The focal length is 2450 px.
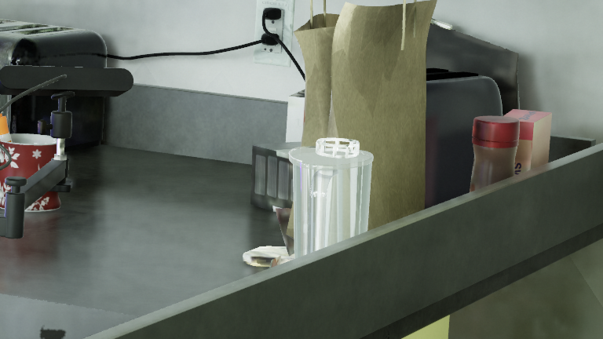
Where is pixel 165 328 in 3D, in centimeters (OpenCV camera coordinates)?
(-12.6, 14.7, 225.7)

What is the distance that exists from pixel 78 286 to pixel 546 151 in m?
0.804

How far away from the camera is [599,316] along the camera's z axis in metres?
3.625

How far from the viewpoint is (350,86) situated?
2.977m

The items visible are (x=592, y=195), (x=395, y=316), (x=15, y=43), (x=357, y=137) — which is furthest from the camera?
(x=15, y=43)

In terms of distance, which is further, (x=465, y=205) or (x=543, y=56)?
(x=543, y=56)

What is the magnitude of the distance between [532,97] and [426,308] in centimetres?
78.8

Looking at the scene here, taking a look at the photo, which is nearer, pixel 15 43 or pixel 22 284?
pixel 22 284

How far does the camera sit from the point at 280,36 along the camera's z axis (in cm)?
378.0

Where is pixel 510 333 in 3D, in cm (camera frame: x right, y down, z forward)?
(31.5, 24.8, 368.7)

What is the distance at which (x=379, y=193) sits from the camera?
9.966ft

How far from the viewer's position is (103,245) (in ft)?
10.186

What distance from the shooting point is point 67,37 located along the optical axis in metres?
3.784

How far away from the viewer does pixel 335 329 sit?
2.639m

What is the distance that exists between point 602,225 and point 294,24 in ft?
1.920

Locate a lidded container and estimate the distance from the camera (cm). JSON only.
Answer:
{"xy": [341, 158], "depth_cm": 276.1}

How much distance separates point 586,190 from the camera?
343.7cm

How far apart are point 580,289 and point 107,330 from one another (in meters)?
1.554
